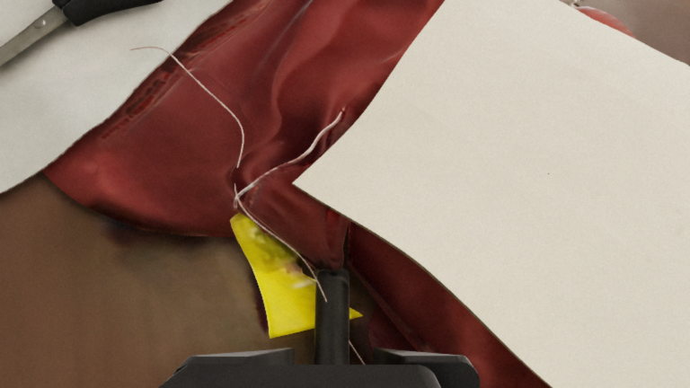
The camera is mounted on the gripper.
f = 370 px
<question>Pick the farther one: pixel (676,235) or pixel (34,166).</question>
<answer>pixel (34,166)</answer>
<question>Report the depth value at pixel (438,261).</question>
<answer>about 124 mm</answer>
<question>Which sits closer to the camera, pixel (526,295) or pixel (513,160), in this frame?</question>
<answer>pixel (526,295)</answer>
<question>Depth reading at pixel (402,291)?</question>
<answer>about 169 mm</answer>
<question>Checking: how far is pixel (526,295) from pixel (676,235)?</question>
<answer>about 68 mm</answer>
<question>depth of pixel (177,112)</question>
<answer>about 182 mm</answer>
